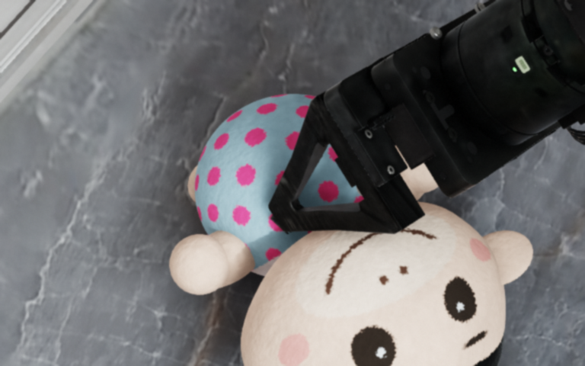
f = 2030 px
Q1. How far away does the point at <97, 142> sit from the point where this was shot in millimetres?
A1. 1019

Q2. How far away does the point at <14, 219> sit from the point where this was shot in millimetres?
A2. 1000

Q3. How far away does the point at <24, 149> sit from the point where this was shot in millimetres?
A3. 1018

